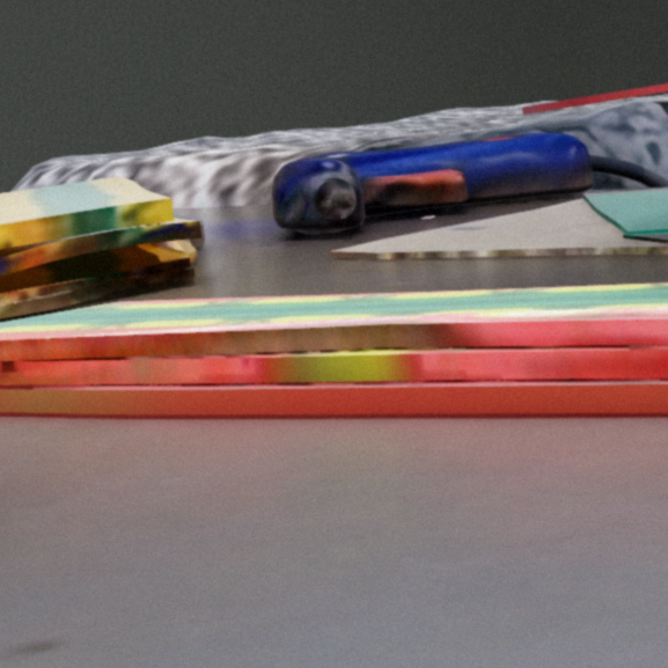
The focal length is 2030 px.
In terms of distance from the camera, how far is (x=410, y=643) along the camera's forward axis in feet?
0.703

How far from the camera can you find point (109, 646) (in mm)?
226

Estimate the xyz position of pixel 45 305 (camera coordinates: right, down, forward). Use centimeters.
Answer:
(-8.0, -0.8, 56.8)

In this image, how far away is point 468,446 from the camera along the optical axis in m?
0.316

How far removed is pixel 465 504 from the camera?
276 millimetres

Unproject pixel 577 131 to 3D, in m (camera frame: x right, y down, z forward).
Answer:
(0.100, -0.084, 0.836)

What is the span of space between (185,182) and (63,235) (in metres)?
0.406

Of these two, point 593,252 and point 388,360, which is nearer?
point 388,360

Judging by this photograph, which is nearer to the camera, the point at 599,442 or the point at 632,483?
the point at 632,483

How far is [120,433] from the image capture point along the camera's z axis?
0.362 meters

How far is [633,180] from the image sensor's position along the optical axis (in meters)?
0.806

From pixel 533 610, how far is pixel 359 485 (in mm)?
77

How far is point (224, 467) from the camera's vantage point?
0.321 m

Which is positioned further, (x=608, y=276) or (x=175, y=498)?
(x=608, y=276)

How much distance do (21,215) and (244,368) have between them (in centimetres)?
23.5

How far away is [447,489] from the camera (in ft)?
0.941
